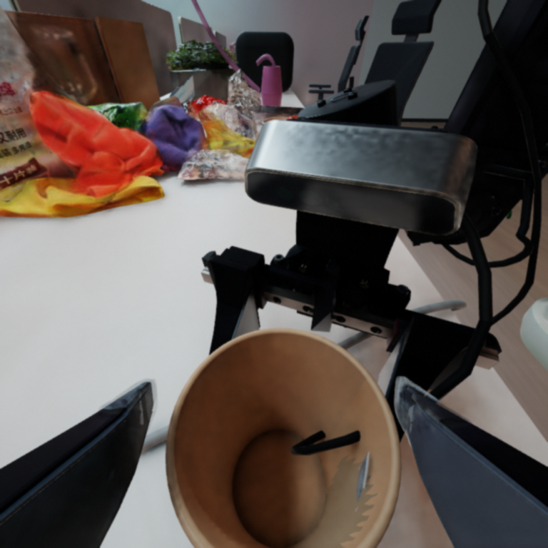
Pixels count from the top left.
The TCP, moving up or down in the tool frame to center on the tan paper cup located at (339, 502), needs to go 6.3 cm down.
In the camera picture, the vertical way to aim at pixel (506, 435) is down.
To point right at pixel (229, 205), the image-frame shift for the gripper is up.
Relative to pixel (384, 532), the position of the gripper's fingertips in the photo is higher.
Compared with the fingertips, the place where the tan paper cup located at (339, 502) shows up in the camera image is lower.
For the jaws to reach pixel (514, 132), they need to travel 13.9 cm right, 10.5 cm up and 9.2 cm forward.
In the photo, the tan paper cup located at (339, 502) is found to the right of the gripper.
